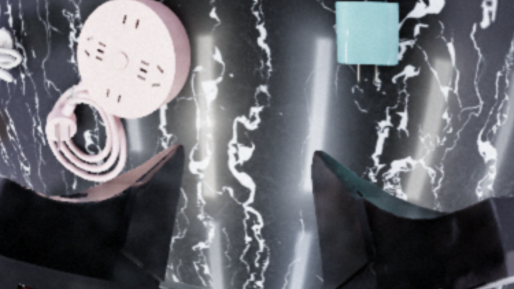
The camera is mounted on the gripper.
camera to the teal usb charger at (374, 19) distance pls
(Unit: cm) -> 17.6
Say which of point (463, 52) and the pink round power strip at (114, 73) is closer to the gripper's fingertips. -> pink round power strip at (114, 73)
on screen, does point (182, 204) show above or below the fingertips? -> below
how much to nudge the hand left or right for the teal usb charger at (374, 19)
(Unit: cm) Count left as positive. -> -7.8
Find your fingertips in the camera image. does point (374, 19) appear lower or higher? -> higher
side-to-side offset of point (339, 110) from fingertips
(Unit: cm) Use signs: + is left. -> -6.8
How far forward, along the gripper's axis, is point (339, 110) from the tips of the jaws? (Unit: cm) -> 7.7
